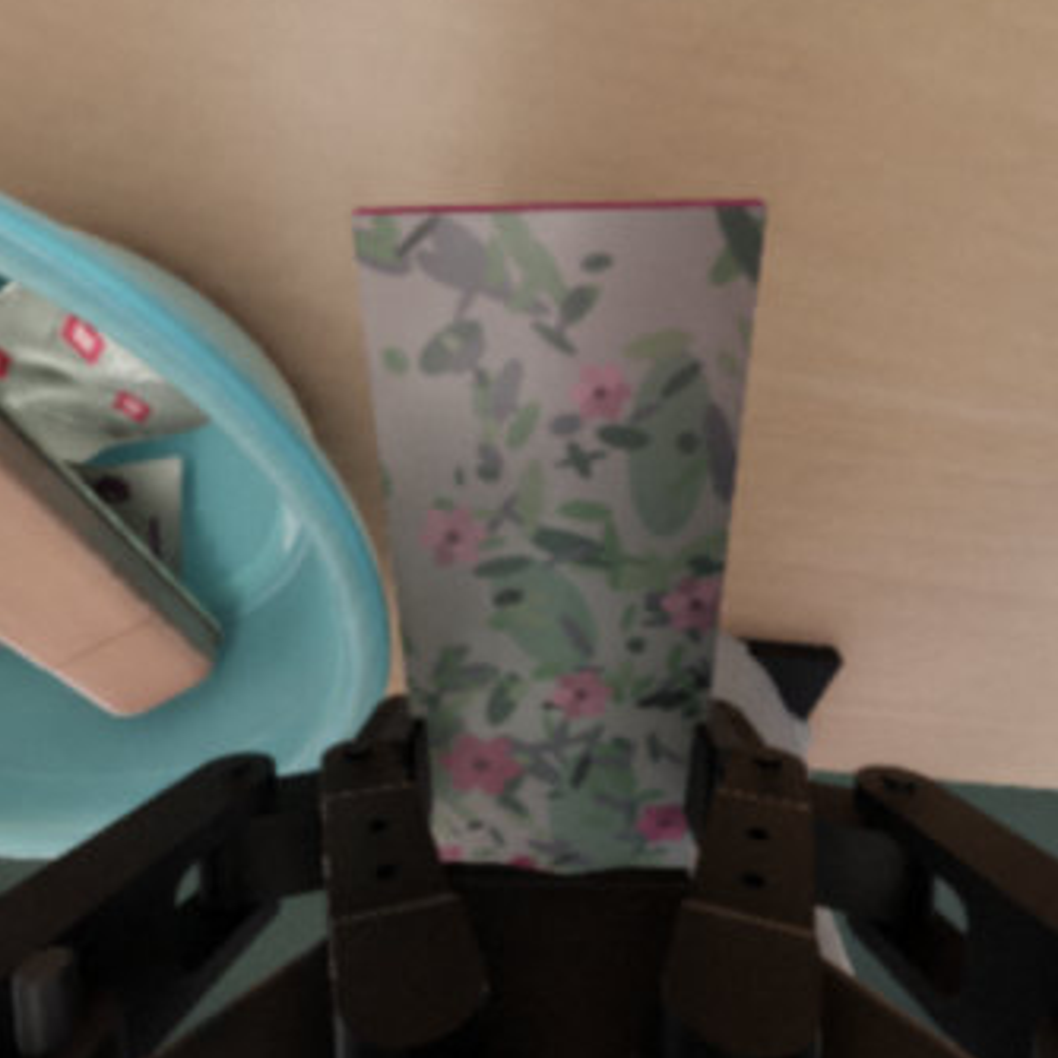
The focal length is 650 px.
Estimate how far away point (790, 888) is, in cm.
6.8
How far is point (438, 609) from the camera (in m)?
0.12
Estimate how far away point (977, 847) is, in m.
0.08
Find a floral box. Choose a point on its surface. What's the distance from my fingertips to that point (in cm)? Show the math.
Where the fingertips would meet: at (557, 725), depth ≈ 14.9 cm
Floral box: at (495, 318), depth ≈ 9.4 cm
Ahead = object depth − fingertip depth = 9.4 − 14.9 = -5.5 cm
Right of the fingertips ≈ -1.1 cm
Down from the fingertips ≈ -7.5 cm
Distance = √(ahead² + right² + down²) = √((-5.5)² + (-1.1)² + (-7.5)²) = 9.4 cm
